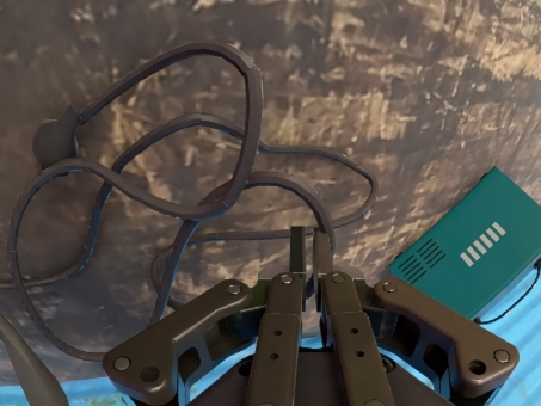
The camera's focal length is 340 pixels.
(1) I want to know how far pixel (481, 339) is from the camera. [cm]
Solution: 8.7 cm
(2) Is it more than 5.4 cm from the camera to pixel (340, 294)? (yes/no)
Solution: yes
(3) What's the 3D distance the green welding machine at (467, 247) to pixel (340, 294), in cm?
Solution: 39.1 cm
